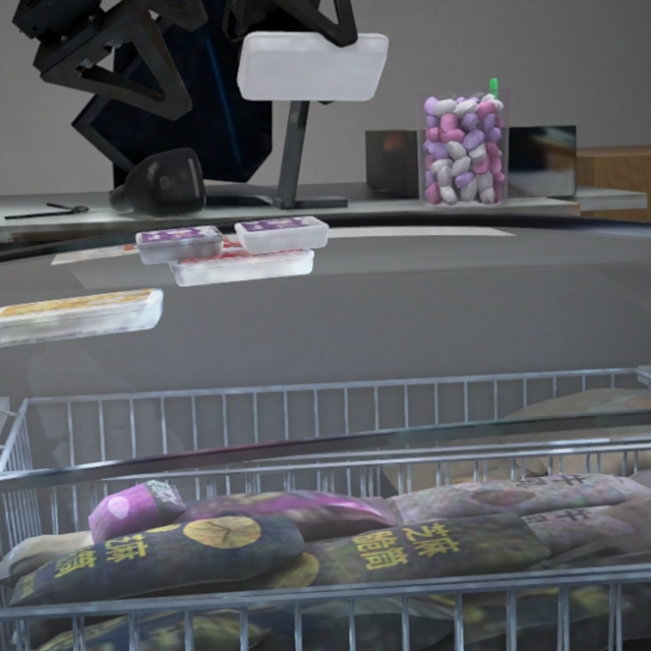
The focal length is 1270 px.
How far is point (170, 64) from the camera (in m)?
0.678
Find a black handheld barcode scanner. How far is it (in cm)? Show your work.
Position in the image: (165, 186)
Opposite edges: (149, 156), (161, 217)
Apparent size = sqrt((161 - 149)^2 + (217 - 156)^2) = 62 px
Real size ≈ 6.4 cm
Depth = focal length * real size / apparent size = 1270 * 6.4 / 62 = 131.1 cm
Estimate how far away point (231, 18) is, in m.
0.916
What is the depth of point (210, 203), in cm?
144.9
